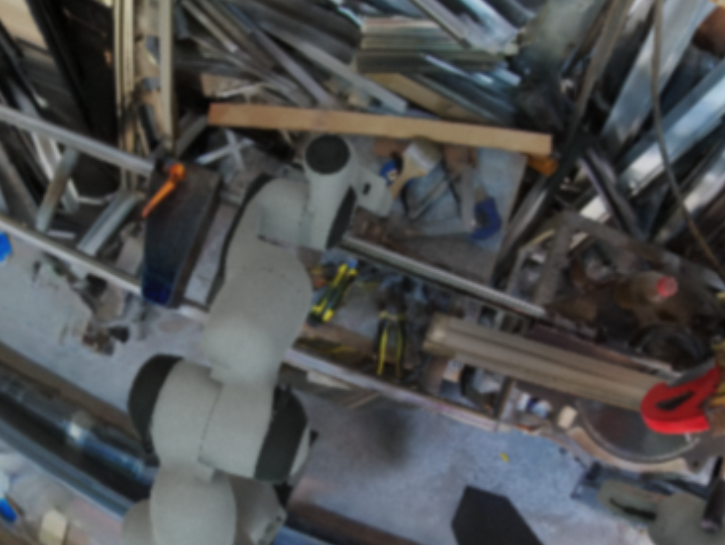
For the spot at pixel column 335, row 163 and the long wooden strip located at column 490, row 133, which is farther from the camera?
The long wooden strip located at column 490, row 133.
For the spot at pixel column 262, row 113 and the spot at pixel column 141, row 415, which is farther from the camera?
The spot at pixel column 262, row 113.
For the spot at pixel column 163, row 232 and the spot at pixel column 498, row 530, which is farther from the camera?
The spot at pixel column 498, row 530.
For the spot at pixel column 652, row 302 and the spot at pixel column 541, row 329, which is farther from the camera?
The spot at pixel column 541, row 329.
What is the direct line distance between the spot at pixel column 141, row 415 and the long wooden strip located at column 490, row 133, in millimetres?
Approximately 896 mm.
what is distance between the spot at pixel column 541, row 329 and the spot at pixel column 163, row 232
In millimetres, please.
Approximately 747 mm.
